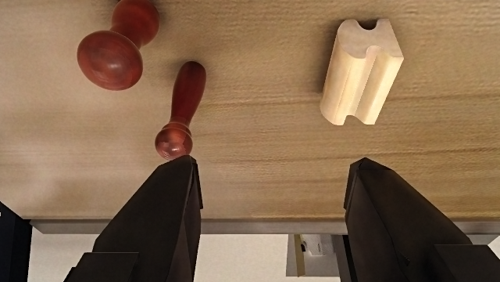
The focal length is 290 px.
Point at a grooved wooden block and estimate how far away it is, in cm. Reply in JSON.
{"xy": [381, 57], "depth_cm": 15.1}
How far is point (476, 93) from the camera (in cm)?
20.1
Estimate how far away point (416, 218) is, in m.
0.067
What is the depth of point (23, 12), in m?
0.167
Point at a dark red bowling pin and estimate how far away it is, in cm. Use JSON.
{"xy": [192, 74], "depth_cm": 17.7}
